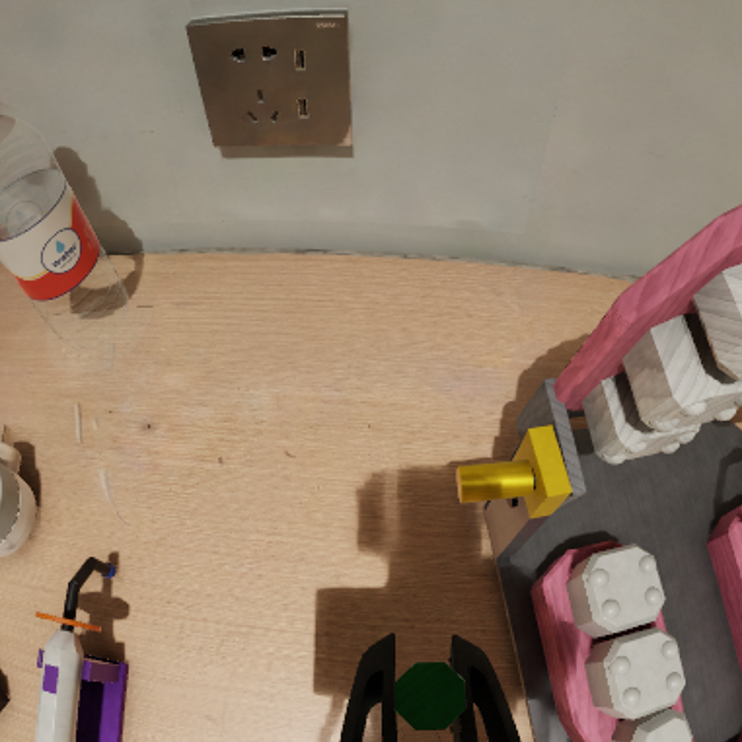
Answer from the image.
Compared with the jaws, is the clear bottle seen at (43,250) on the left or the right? left
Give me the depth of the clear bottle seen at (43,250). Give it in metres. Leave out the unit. 0.265
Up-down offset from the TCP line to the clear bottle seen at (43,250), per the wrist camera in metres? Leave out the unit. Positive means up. 0.059
